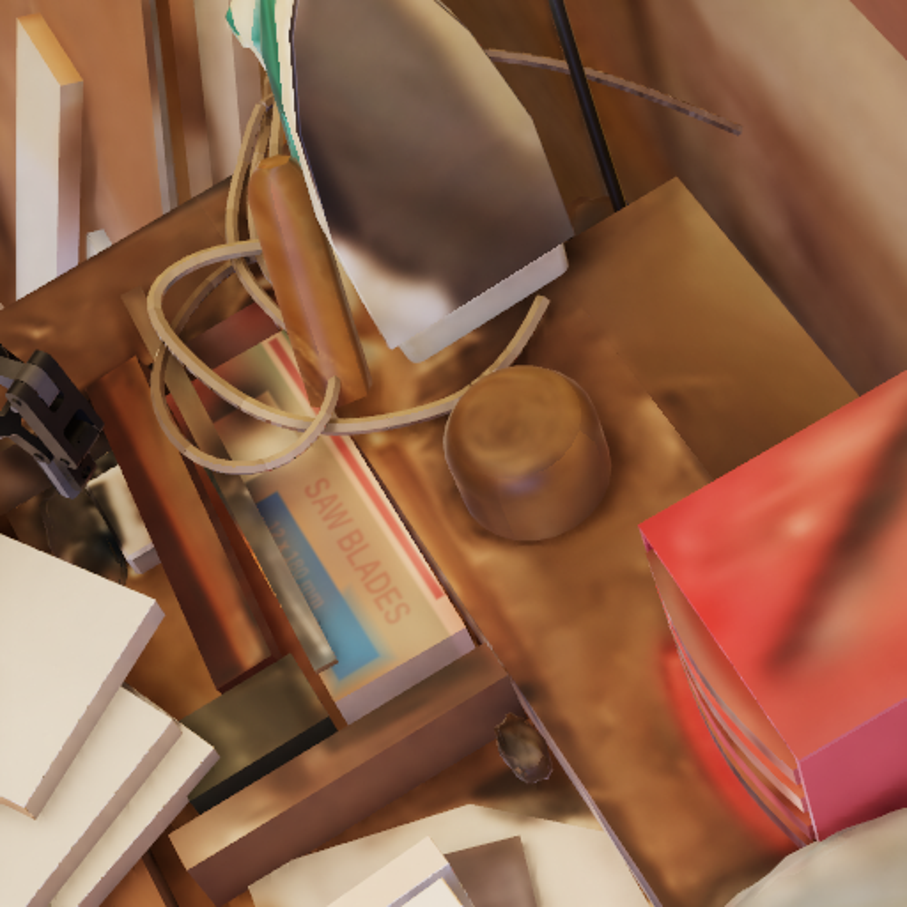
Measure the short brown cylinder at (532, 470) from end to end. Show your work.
Real size ≈ 8.2 cm
Endpoints: (499, 370), (554, 536)
Size in pixels = √((554 - 499)² + (536 - 370)²) = 175 px
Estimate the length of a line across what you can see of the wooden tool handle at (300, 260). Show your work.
Real size ≈ 12.9 cm
Endpoints: (269, 157), (344, 405)
Size in pixels = √((344 - 269)² + (405 - 157)²) = 259 px
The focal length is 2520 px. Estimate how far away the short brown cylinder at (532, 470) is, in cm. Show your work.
Depth = focal length · real size / size in pixels = 2520 · 8.2 / 175 = 118.1 cm
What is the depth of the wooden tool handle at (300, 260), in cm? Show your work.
Depth = focal length · real size / size in pixels = 2520 · 12.9 / 259 = 125.5 cm
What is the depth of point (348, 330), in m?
1.23
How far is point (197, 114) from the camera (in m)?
1.54
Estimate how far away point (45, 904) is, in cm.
113.4
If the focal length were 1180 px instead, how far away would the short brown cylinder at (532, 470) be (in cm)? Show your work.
Depth = focal length · real size / size in pixels = 1180 · 8.2 / 175 = 55.3 cm
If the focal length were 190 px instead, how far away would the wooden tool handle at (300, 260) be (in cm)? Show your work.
Depth = focal length · real size / size in pixels = 190 · 12.9 / 259 = 9.5 cm
